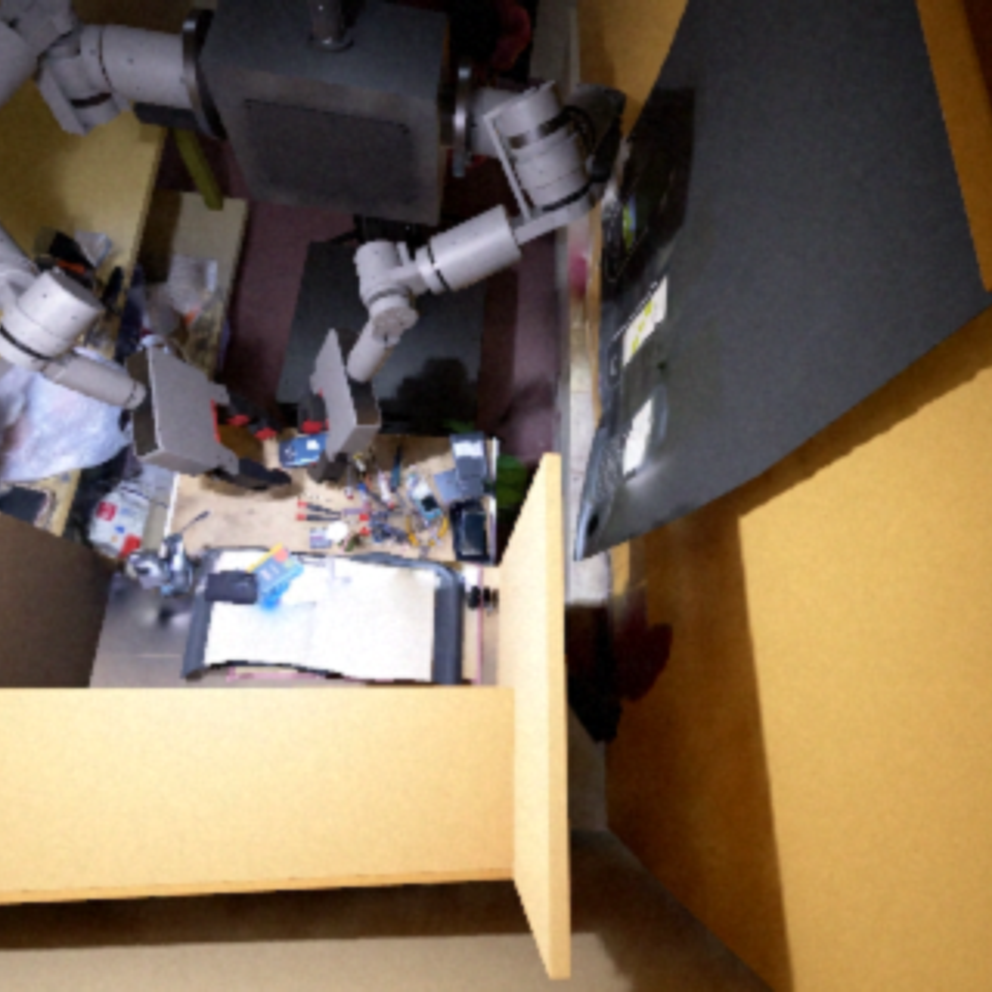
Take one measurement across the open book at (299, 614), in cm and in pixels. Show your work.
True size ≈ 42.9 cm
Edges: (192, 611), (464, 620)
Size in pixels = √((464 − 192)² + (620 − 611)²) = 272 px
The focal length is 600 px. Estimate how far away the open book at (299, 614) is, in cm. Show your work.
Distance = focal length × true size / size in pixels = 600 × 42.9 / 272 = 94.6 cm
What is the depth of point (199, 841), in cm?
65.4
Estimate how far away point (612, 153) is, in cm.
97.0
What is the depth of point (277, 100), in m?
0.852
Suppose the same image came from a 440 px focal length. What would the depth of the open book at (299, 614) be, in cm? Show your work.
Distance = focal length × true size / size in pixels = 440 × 42.9 / 272 = 69.4 cm
